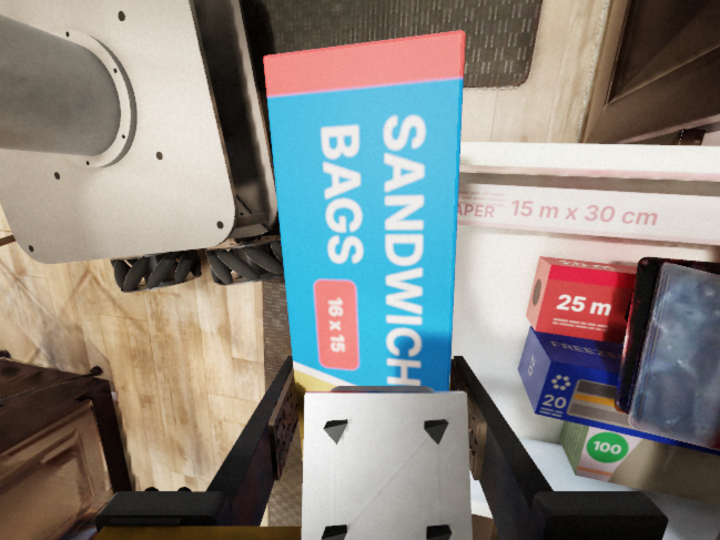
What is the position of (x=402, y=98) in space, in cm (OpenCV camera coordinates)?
(1.3, -5.2, 10.4)

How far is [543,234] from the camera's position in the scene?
33.3 centimetres

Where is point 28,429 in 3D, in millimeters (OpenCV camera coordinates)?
(-881, 428, 891)

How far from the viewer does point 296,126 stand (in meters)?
0.114

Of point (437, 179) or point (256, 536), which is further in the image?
point (437, 179)

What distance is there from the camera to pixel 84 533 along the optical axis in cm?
100.4

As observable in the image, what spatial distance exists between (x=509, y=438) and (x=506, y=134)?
2.271 ft

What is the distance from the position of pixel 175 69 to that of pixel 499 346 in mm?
579

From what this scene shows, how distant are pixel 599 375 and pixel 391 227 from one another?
10.64 inches

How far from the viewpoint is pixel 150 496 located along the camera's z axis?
0.077 m

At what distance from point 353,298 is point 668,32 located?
48.6cm

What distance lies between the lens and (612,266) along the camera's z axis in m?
0.308

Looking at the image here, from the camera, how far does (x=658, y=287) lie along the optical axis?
0.235 meters

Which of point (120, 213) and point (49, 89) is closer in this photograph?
point (49, 89)

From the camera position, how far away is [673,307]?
9.02 inches

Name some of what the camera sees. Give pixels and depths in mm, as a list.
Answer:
- blue sandwich bag box [399, 139]: 107 mm
- pale pink baking paper box [702, 215]: 257 mm
- red foil box [561, 293]: 301 mm

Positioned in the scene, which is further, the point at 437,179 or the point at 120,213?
the point at 120,213

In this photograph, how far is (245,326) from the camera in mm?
929
